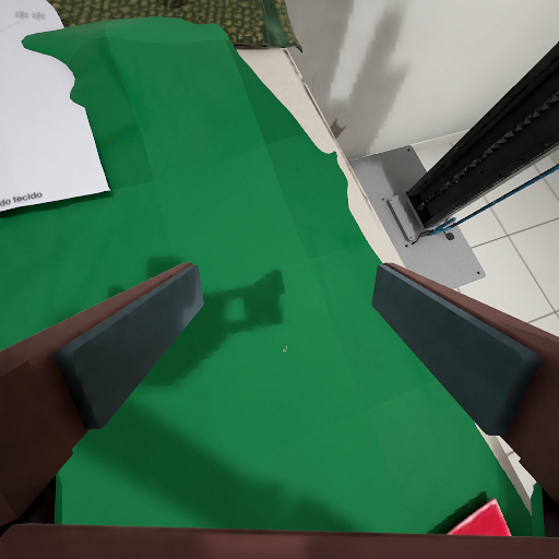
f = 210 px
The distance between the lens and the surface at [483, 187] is 19 in.
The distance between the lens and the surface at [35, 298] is 7 in.
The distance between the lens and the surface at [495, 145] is 18 in.
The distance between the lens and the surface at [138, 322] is 2 in.
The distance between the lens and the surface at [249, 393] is 7 in.
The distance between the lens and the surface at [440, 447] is 7 in.
